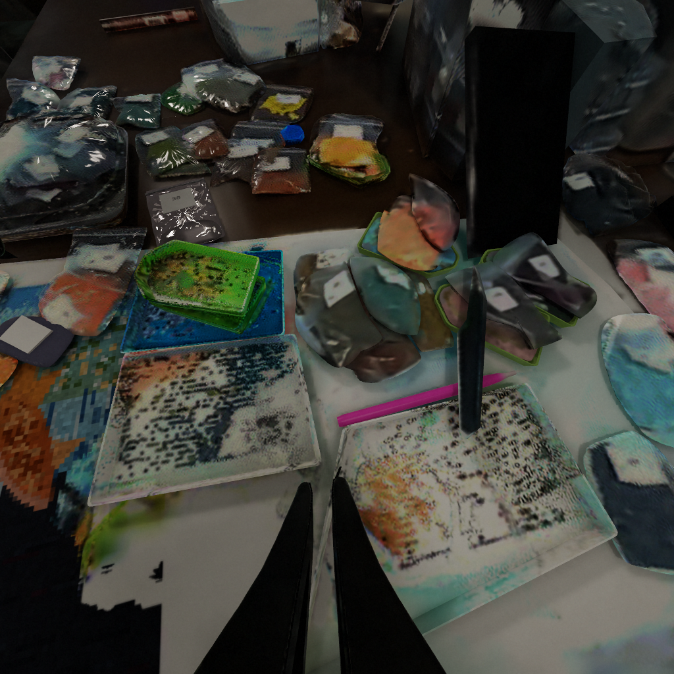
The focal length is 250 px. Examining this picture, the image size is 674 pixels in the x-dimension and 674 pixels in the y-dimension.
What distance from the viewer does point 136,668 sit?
11.5 centimetres

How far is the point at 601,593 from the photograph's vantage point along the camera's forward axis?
12.8 cm

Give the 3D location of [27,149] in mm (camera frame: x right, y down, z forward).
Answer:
(-282, -172, 231)

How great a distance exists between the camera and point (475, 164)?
0.647 feet

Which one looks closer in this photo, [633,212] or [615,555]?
[615,555]

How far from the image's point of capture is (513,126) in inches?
7.70

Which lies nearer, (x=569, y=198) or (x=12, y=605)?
(x=12, y=605)

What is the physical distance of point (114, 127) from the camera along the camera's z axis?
10.06 inches

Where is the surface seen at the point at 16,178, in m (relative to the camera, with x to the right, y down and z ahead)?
(-0.275, -0.136, 0.218)

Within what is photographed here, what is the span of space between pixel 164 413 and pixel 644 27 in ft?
1.394

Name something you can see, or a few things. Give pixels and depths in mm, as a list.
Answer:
- olive packet (176, 159): 249 mm
- white tray (174, 392): 161 mm
- black slab (528, 62): 189 mm

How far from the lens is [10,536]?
0.133 m

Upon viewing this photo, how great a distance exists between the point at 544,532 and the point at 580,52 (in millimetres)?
327

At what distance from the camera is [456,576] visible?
12.7cm

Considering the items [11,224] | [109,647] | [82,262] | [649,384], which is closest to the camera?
[109,647]

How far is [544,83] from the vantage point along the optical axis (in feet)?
0.633

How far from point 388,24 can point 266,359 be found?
0.434m

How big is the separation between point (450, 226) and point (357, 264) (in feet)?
0.268
